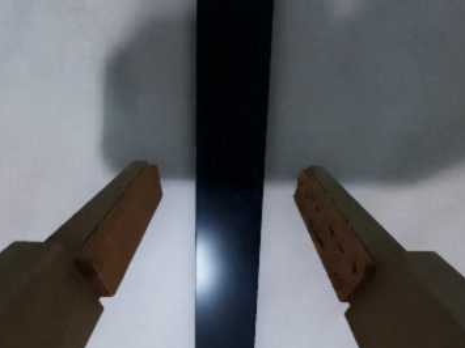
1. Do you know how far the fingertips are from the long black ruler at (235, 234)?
About 33 mm
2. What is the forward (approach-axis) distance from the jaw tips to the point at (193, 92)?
About 36 mm
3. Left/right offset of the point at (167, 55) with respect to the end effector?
Left 25 mm
